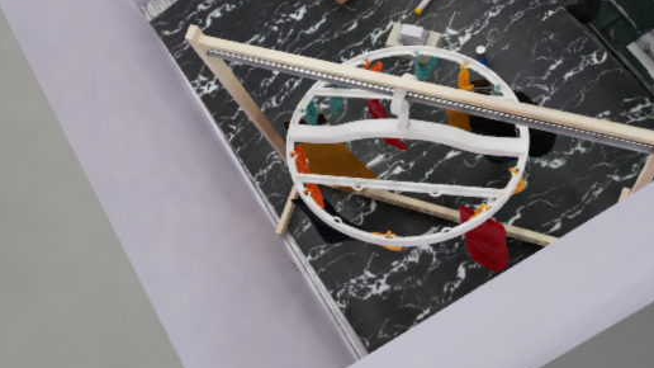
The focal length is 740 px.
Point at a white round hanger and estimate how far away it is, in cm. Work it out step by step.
Pixel: (371, 130)
Opposite edges: (287, 136), (505, 202)
Size in the image = √((505 - 287)² + (202 - 136)²) = 228 px
Physical size ≈ 31.7 cm
Distance = focal length · physical size / size in the image = 740 · 31.7 / 228 = 102.9 cm
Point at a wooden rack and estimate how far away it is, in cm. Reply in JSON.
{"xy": [572, 126], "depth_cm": 83.0}
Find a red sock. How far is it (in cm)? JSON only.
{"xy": [487, 248], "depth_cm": 119.1}
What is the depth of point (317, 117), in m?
1.15
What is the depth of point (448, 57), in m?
1.08
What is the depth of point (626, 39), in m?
1.42
